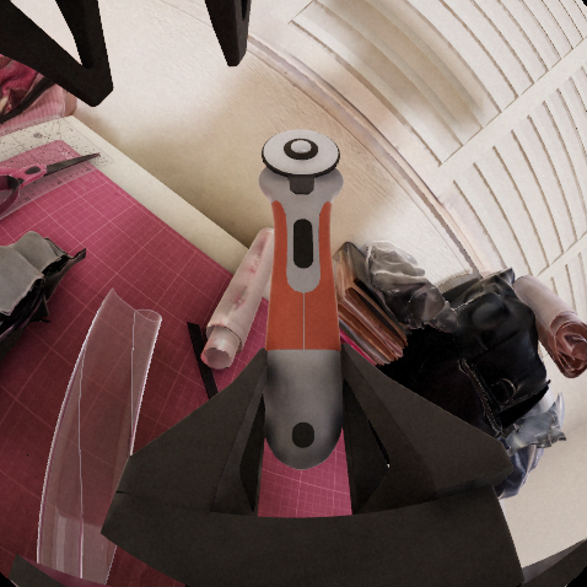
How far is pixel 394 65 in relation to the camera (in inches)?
10.53

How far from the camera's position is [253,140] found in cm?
35.8

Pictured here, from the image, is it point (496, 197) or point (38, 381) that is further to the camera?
point (496, 197)

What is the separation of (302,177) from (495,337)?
27.2cm

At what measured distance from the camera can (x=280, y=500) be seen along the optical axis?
0.209 meters

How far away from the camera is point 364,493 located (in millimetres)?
75

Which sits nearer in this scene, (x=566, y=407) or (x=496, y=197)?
(x=496, y=197)

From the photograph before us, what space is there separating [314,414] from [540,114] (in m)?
0.520

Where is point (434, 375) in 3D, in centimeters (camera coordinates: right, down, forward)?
(16.4, 9.6, 29.1)

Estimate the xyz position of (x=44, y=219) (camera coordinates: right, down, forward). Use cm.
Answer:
(-24.3, -7.1, 19.1)

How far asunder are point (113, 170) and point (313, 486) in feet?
1.479

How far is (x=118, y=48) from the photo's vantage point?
259 millimetres

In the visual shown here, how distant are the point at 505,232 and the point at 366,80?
1.114 feet

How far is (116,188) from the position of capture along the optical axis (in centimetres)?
28.2

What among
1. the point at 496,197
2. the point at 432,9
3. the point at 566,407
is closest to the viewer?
the point at 432,9

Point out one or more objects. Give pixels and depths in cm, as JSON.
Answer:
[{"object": "crumpled plastic bag", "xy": [391, 260], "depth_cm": 35.4}]

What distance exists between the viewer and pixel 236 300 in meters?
0.275

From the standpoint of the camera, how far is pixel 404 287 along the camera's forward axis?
30.7 centimetres
